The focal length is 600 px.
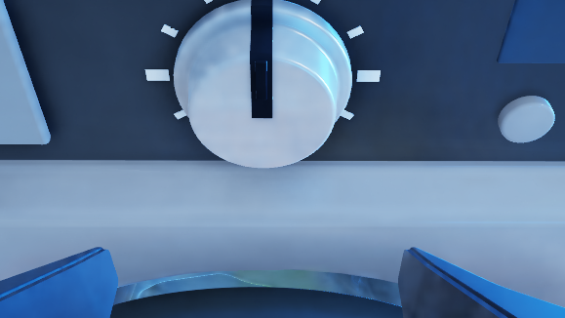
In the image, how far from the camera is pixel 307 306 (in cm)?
21.6

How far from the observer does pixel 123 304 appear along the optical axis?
0.225 meters

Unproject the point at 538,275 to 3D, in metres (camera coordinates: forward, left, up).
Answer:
(0.216, -0.093, -0.042)

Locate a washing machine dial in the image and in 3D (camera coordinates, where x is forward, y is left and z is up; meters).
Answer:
(234,74), at (0.148, 0.012, 0.021)

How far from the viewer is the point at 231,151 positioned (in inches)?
6.55

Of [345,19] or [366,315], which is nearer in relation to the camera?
[345,19]

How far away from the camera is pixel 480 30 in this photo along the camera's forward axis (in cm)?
16.2

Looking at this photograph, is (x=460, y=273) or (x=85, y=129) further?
(x=85, y=129)

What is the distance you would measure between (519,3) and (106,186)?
13.7cm

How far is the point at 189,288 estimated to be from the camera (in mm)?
441

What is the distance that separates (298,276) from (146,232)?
224 millimetres

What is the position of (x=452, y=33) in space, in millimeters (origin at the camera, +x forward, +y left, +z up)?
(162, -46, 34)

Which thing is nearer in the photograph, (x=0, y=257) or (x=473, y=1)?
(x=473, y=1)

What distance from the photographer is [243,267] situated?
212mm

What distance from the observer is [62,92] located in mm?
175

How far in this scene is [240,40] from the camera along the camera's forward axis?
149 mm

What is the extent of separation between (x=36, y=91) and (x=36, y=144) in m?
0.022

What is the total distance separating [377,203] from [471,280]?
10.5 centimetres
